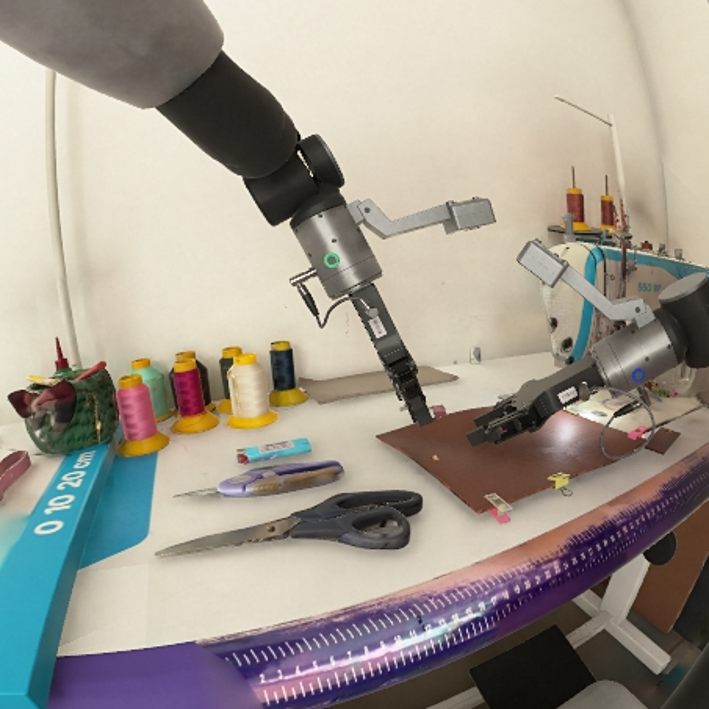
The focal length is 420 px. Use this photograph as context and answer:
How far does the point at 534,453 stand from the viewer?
1.289 ft

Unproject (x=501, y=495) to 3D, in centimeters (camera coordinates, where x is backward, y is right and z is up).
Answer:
(-31.8, 12.3, -11.1)

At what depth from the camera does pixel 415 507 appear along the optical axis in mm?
308

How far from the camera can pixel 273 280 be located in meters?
0.657

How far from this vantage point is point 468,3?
703mm

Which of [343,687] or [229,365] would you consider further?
[229,365]

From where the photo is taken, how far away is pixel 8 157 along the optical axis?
452 mm

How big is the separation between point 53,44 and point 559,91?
1080 millimetres

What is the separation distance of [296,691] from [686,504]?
0.397 metres

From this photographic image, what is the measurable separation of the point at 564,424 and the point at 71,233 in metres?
0.731

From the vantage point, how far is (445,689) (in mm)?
770

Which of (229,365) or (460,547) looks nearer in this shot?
(460,547)

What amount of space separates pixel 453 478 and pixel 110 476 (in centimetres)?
35.5

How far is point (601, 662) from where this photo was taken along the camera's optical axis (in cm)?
76.6

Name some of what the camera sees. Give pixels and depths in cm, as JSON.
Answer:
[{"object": "green tool basket", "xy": [60, 415], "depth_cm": 37.8}, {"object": "large dark grey scissors", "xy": [324, 526], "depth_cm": 28.5}, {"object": "white thread cone", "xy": [249, 390], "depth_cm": 51.6}]

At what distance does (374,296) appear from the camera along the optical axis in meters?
0.379

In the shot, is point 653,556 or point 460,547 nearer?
point 460,547

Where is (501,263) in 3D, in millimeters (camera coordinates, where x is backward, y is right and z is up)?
(-823, 303, 191)
